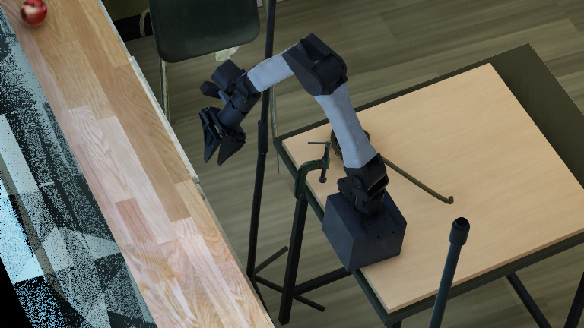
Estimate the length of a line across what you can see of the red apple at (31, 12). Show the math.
True size ≈ 6.7 cm
Endpoints: (19, 12), (46, 12)
Size in the image = 46 - 19 = 27 px
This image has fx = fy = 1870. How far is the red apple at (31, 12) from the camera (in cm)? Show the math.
Depth = focal length · true size / size in the image = 1870 · 6.7 / 27 = 464.0 cm
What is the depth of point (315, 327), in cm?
525.1
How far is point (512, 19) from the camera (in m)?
6.134
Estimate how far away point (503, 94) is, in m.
4.806
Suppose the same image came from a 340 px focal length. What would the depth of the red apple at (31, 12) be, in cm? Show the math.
Depth = focal length · true size / size in the image = 340 · 6.7 / 27 = 84.4 cm
